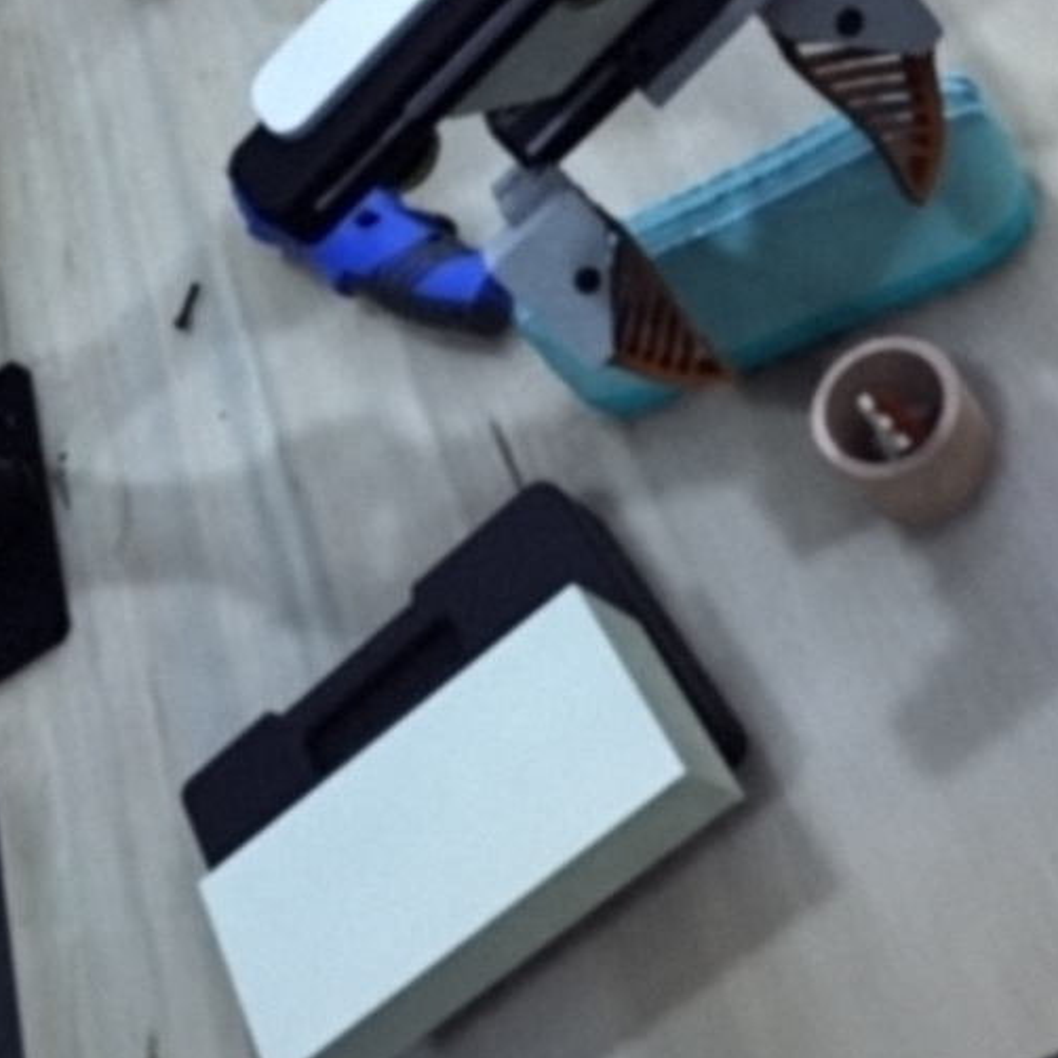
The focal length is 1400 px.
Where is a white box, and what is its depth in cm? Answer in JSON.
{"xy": [441, 890], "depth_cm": 49.0}
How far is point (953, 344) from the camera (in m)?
0.586
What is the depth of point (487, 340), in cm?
70.0
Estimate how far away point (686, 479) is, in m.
0.623
